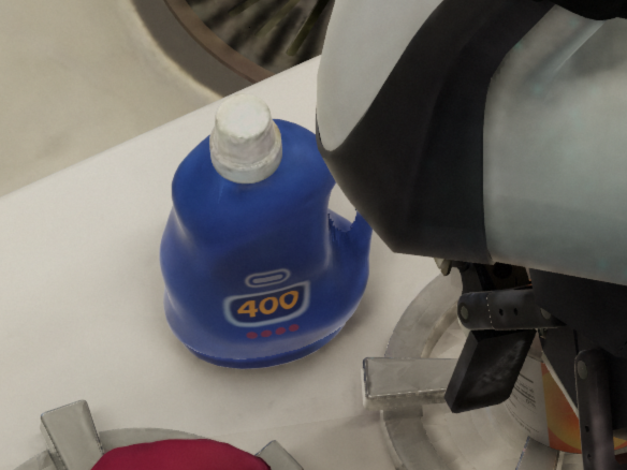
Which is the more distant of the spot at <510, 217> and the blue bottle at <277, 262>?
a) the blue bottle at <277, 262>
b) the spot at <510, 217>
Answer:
a
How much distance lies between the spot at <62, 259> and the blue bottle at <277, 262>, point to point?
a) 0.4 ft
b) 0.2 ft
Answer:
a
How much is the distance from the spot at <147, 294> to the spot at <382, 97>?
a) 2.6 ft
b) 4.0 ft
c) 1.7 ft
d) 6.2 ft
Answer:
c
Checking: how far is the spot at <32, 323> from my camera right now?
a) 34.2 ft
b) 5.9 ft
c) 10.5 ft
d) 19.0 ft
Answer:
b
